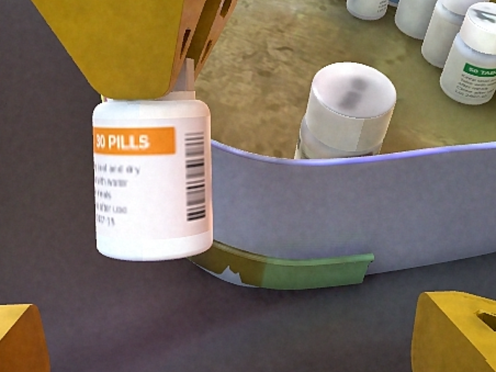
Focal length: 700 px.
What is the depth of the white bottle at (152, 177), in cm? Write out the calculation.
Physical span ≈ 3.3 cm
Endpoints: (150, 100), (155, 261)
Apparent span = sqrt((155 - 150)^2 + (261 - 100)^2) = 161 px
Depth = focal length * physical span / apparent span = 700 * 3.3 / 161 = 14.3 cm
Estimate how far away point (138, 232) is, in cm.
14.3
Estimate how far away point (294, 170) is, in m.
0.241
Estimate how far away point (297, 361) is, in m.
0.270
